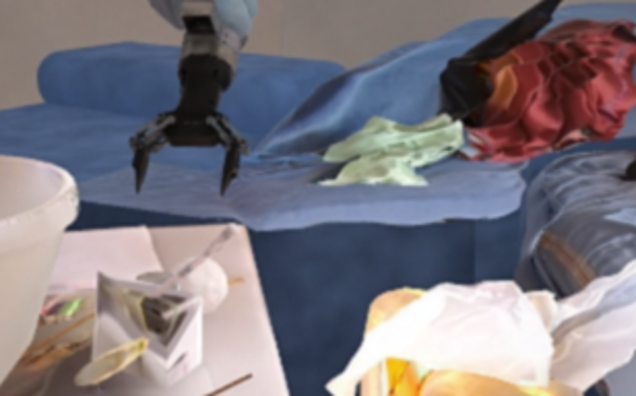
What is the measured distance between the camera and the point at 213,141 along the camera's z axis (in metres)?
1.468

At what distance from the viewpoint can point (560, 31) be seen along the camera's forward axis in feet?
8.368

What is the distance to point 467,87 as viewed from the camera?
8.015 feet

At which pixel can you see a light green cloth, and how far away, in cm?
(401, 149), 229.6 cm

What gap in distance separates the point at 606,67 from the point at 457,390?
1032 millimetres

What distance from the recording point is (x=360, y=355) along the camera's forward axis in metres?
1.351

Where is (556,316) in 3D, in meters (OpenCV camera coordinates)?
(0.305, 0.152, 1.508)

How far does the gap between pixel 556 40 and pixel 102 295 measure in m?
1.517

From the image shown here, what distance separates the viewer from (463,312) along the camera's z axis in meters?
1.272

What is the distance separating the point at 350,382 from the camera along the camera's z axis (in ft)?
4.616

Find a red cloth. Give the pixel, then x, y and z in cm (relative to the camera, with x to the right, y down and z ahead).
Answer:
(554, 108), at (46.6, -17.7, 233.6)

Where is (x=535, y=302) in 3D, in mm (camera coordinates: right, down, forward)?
(279, 133, 1510)

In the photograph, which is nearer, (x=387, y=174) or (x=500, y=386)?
(x=500, y=386)

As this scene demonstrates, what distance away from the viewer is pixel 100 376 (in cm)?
109.3

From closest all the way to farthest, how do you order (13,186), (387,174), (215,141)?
(13,186) → (215,141) → (387,174)

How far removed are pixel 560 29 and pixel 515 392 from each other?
1.205m

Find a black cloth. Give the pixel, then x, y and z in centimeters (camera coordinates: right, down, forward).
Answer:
(455, 85), at (28.3, -23.2, 245.0)

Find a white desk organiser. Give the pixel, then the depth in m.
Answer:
[168, 347], 1.156 m

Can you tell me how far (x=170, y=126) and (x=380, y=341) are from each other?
15.10 inches

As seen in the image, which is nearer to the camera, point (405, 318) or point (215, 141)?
point (405, 318)

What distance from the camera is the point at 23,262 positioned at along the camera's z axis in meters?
1.065
